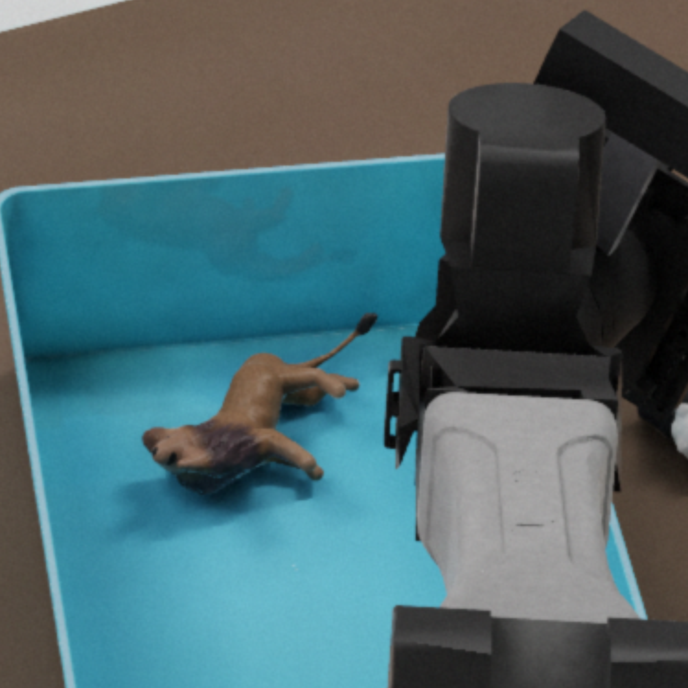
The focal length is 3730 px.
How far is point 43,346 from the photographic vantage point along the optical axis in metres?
1.77

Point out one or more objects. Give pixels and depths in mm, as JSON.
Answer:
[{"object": "brown lion toy", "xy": [245, 438], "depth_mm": 1692}]

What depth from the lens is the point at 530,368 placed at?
1.31 m

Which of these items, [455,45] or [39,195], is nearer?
[39,195]

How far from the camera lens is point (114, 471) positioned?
1723 millimetres

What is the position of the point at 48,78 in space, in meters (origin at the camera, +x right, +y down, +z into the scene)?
(-0.151, -0.136, 1.916)

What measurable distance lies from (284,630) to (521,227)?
0.39 meters

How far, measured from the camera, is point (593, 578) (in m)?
1.14

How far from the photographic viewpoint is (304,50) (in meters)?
1.95

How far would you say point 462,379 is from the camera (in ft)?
4.24

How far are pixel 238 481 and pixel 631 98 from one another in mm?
406

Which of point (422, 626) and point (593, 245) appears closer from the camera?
point (422, 626)

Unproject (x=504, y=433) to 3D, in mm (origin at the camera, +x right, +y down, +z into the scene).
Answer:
(54, 30, 1242)

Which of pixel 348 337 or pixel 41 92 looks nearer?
pixel 348 337

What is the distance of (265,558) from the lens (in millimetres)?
1689

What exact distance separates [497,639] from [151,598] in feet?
1.88

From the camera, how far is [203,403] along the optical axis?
175.8cm

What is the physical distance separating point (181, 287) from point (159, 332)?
0.03 metres
